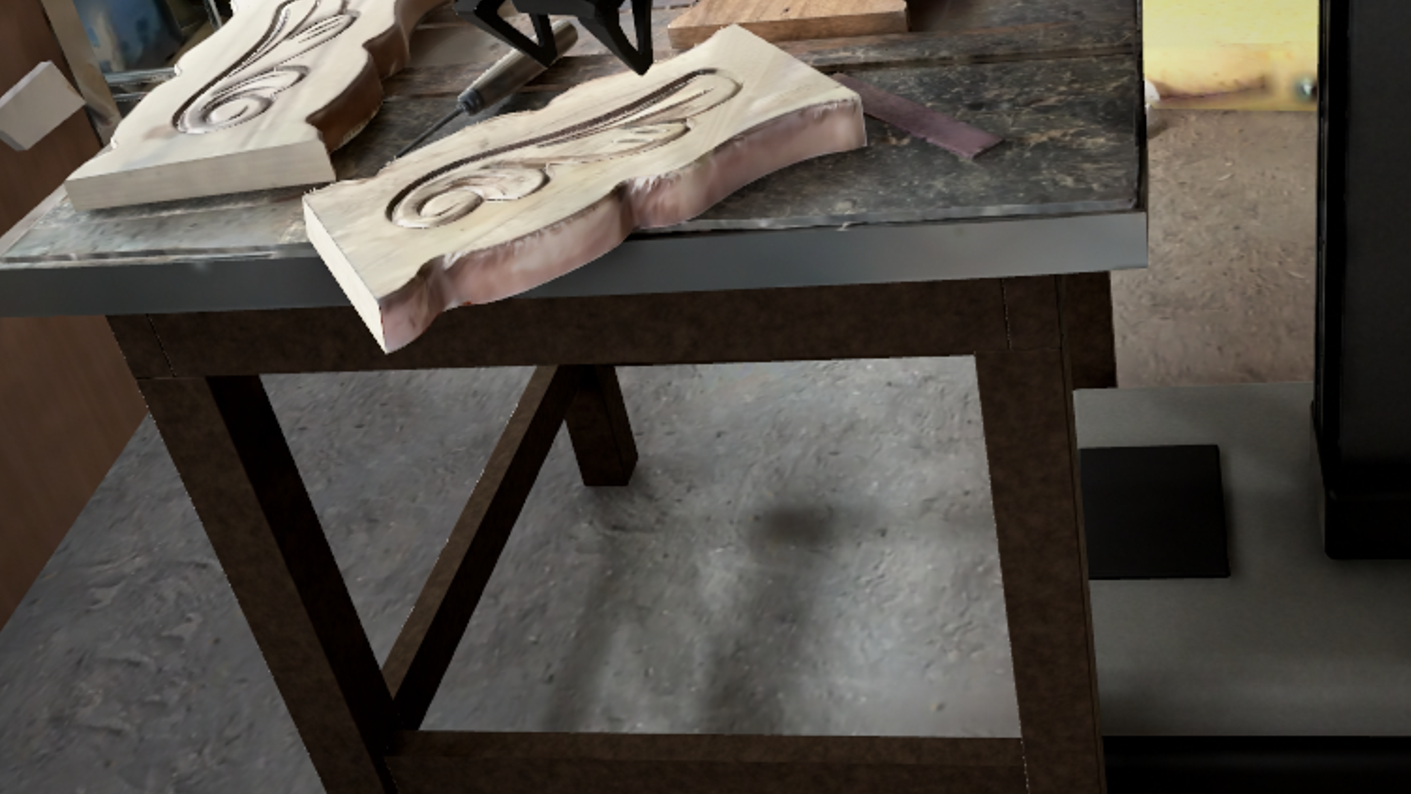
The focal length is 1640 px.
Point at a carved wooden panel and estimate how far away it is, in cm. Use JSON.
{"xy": [541, 216], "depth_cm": 100.8}
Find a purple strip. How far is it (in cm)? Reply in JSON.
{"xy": [914, 113], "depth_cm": 112.3}
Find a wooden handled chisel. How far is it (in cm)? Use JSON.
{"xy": [486, 85], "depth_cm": 121.5}
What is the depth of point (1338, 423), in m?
1.53
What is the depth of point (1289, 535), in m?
1.61
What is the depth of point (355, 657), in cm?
141.9
